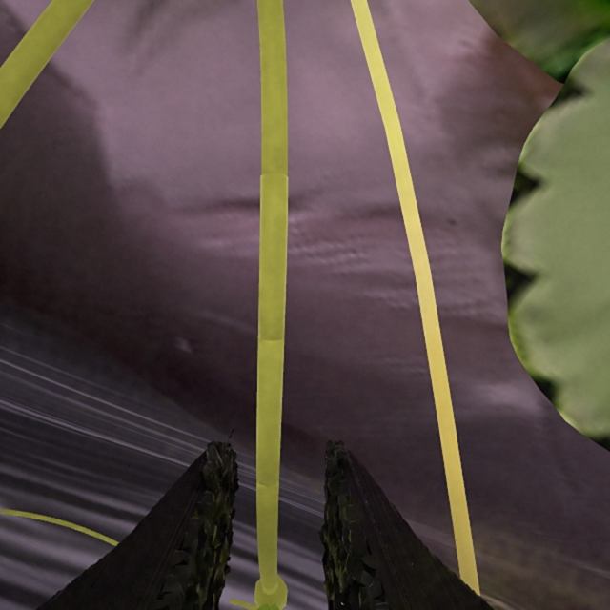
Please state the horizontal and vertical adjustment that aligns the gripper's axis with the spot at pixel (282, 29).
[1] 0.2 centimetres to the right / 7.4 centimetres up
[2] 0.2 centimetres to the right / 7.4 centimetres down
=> 1
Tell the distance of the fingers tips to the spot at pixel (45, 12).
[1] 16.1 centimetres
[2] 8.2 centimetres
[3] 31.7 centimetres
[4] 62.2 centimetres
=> 2
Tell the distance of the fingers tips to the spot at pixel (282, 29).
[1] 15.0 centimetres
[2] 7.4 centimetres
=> 2
